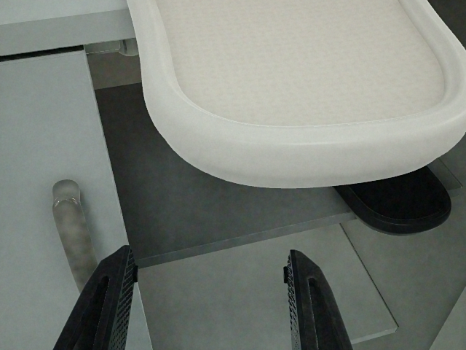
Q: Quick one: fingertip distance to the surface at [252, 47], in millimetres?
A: 58
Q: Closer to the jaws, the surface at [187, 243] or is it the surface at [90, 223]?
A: surface at [90, 223]
